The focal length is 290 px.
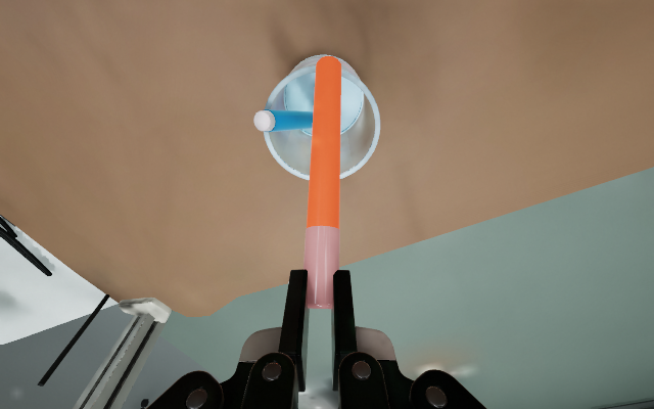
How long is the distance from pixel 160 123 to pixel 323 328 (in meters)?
1.676

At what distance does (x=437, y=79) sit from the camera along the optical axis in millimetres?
285

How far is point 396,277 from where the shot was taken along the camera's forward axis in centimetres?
149.5

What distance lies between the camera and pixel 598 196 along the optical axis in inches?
47.79

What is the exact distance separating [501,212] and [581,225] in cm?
131.6

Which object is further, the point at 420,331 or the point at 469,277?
the point at 420,331

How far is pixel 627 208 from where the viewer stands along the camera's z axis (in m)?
1.245

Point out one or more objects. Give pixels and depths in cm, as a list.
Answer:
- orange felt pen [319, 280]: 11.0 cm
- blue felt pen [266, 123]: 19.0 cm

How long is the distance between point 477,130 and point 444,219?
122 millimetres

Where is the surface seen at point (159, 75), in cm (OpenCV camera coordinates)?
(-16.7, -12.9, 28.5)

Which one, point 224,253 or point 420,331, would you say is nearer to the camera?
point 224,253

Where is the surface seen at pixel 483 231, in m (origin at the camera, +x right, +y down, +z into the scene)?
(0.727, 0.126, 1.322)

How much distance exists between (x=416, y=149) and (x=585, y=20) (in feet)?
0.591

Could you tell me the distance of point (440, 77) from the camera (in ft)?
0.932

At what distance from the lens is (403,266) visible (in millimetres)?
1449

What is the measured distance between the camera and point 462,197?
1.188 feet

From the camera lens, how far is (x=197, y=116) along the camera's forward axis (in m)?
0.307
